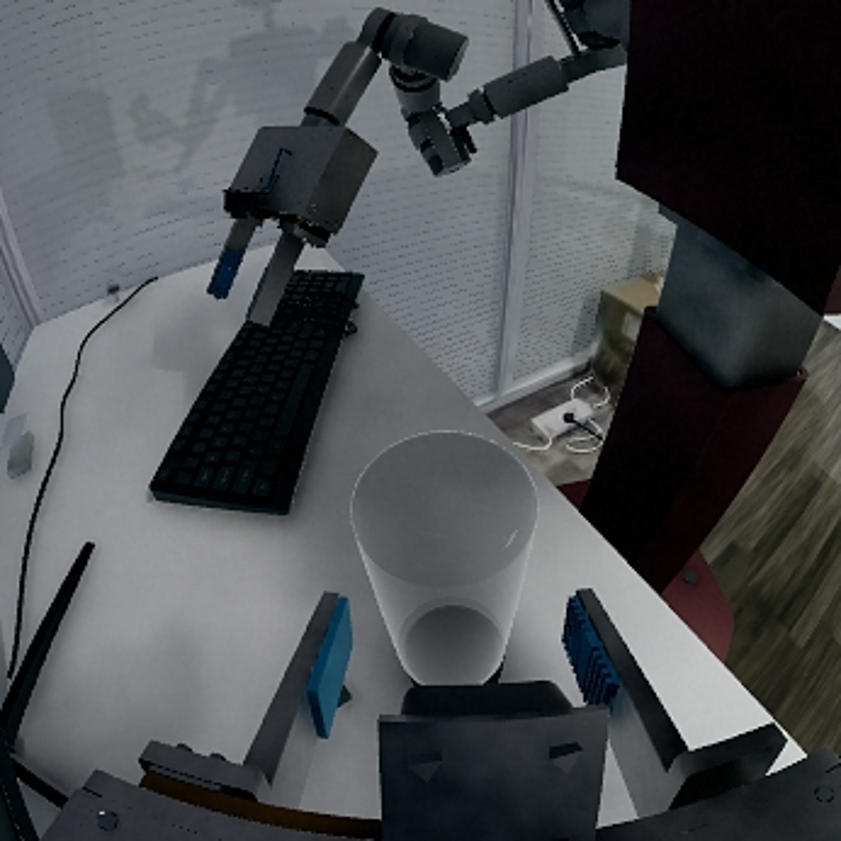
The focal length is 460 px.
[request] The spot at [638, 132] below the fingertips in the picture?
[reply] no
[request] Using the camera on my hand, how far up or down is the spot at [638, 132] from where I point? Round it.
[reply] up 28 centimetres
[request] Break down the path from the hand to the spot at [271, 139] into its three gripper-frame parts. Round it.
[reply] left 17 centimetres; up 28 centimetres; forward 27 centimetres
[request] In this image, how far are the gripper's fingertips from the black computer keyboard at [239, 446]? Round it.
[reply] 32 centimetres
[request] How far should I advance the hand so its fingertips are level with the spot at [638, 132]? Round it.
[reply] 23 centimetres
